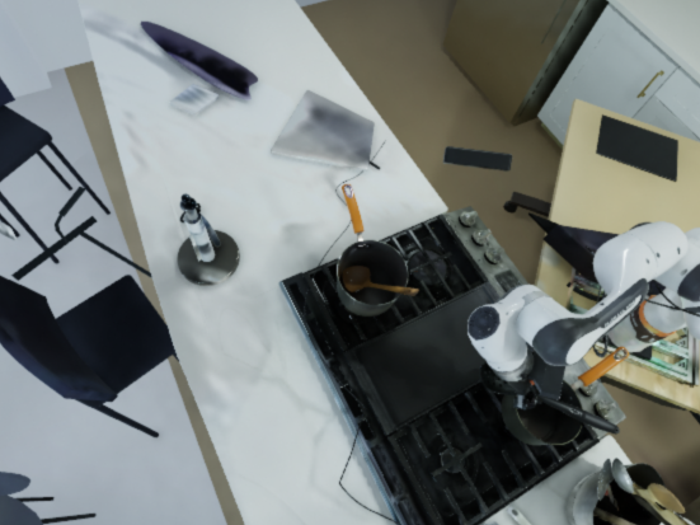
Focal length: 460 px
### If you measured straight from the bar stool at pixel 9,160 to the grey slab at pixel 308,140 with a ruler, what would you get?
roughly 1.17 m

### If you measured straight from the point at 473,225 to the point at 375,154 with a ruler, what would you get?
roughly 0.41 m

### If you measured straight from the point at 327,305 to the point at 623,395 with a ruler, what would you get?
roughly 1.74 m

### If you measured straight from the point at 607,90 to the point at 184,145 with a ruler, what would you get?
roughly 2.11 m

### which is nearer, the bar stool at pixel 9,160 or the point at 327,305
The point at 327,305 is closest.

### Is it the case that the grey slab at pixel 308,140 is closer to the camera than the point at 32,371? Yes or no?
no

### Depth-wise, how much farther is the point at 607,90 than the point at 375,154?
I'd say 0.78 m.

